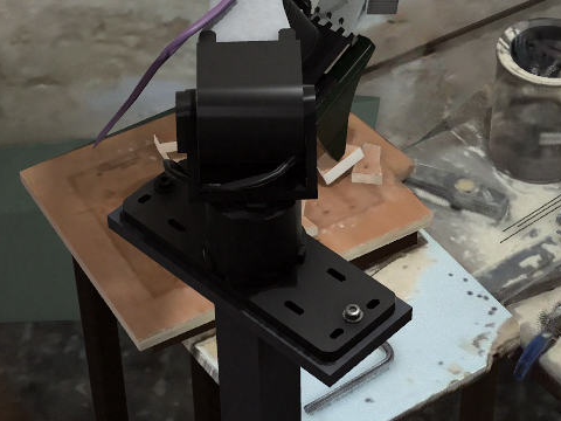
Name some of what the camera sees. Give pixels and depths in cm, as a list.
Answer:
- hex key (372, 373): 157.9 cm

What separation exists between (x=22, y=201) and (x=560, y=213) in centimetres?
78.9

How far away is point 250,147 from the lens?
1.093m

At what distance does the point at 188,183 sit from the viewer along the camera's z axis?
1106mm

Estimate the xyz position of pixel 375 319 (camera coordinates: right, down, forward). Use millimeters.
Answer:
(61, 70, 1128)

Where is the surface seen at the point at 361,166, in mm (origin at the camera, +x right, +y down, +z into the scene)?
(79, -42, 1696)

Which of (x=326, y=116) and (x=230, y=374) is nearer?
(x=230, y=374)

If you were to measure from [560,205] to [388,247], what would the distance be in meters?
0.226

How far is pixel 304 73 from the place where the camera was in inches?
63.77

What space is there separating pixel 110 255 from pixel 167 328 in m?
0.107

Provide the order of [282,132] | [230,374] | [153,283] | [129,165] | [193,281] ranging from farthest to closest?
[129,165], [153,283], [230,374], [193,281], [282,132]

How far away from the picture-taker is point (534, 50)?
180.8 centimetres

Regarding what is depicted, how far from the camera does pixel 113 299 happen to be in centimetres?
159.5

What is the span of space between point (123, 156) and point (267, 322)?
2.037ft

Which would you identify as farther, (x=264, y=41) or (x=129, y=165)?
(x=129, y=165)

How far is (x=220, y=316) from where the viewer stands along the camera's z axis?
3.981 ft

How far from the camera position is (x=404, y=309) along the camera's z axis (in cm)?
114.6

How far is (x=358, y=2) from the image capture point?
1622mm
